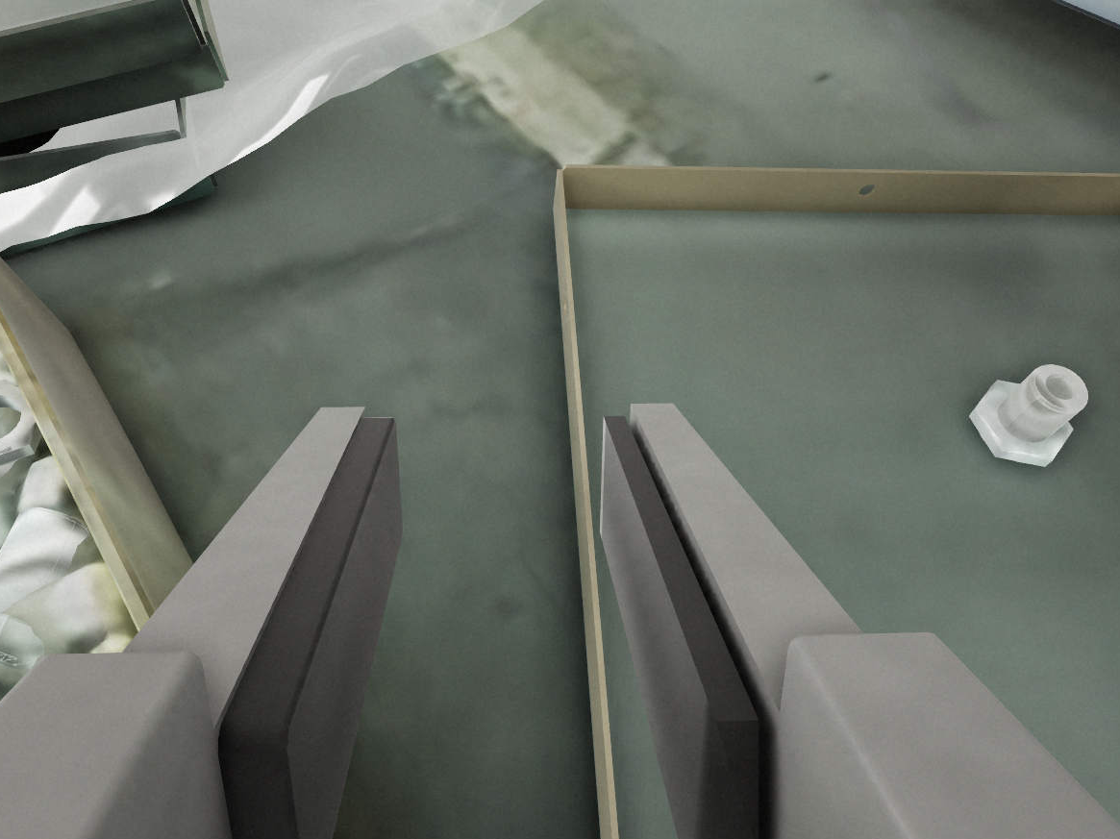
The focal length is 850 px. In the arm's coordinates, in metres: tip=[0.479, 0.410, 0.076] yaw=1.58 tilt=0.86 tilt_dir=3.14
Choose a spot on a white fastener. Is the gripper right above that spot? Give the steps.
White fastener: at (1045, 411)
Going straight down, the gripper lands at: (496, 678)
Gap right in the image: about 0.103 m
Gap up in the image: about 0.042 m
Image right, in the arm's axes = (cos(yaw), sin(yaw)) = (cos(1.58), sin(1.58)) = (-0.009, 1.000)
Image up, in the arm's axes = (-sin(yaw), cos(yaw)) = (-1.000, -0.009)
Move = gap right * image right + gap up * image up = 0.103 * (-0.009, 1.000) + 0.042 * (-1.000, -0.009) = (-0.043, 0.103) m
New position = tip + move = (0.479, 0.410) + (-0.043, 0.103) = (0.436, 0.513) m
Distance to move = sqrt((-0.043)^2 + 0.103^2) = 0.112 m
Lined up (within 0.02 m)? 0.112 >= 0.02, so no
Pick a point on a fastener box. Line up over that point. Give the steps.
Fastener box: at (122, 528)
Going straight down, the gripper lands at: (496, 678)
Gap right in the image: about -0.055 m
Gap up in the image: about 0.015 m
Image right, in the arm's axes = (cos(yaw), sin(yaw)) = (cos(1.58), sin(1.58)) = (-0.009, 1.000)
Image up, in the arm's axes = (-sin(yaw), cos(yaw)) = (-1.000, -0.009)
Move = gap right * image right + gap up * image up = -0.055 * (-0.009, 1.000) + 0.015 * (-1.000, -0.009) = (-0.015, -0.055) m
New position = tip + move = (0.479, 0.410) + (-0.015, -0.055) = (0.464, 0.355) m
Distance to move = sqrt((-0.015)^2 + (-0.055)^2) = 0.057 m
Lined up before the move (within 0.02 m)? 0.057 >= 0.02, so no
